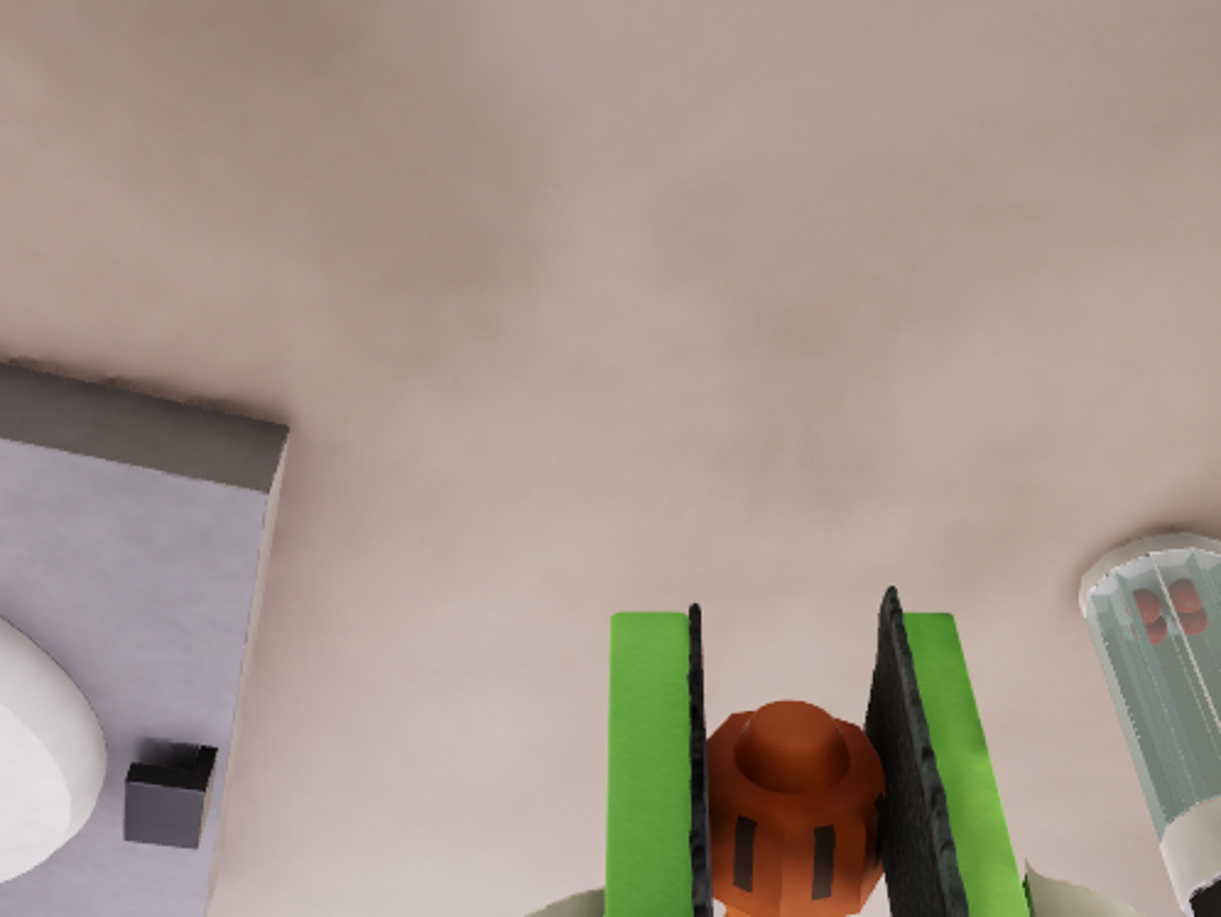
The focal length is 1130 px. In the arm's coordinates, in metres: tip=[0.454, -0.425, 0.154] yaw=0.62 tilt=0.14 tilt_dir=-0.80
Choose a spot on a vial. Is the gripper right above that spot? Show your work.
Vial: pixel (1156, 636)
Spot straight below the gripper: (752, 316)
Offset right in the picture ~ 0.065 m
Offset up in the picture ~ -0.051 m
Picture right, in the arm's axes = (cos(yaw), sin(yaw)) = (cos(0.62), sin(0.62)) = (0.814, 0.581)
Picture up, in the arm's axes = (-sin(yaw), cos(yaw)) = (-0.581, 0.814)
Move = offset right * picture right + offset up * picture up = 0.065 * (0.814, 0.581) + (-0.051) * (-0.581, 0.814) = (0.083, -0.004) m
New position = tip + move = (0.454, -0.425) + (0.083, -0.004) = (0.537, -0.429) m
Distance to move = sqrt(0.083**2 + (-0.004)**2) = 0.083 m
Lined up (within 0.02 m)? 0.083 >= 0.02, so no
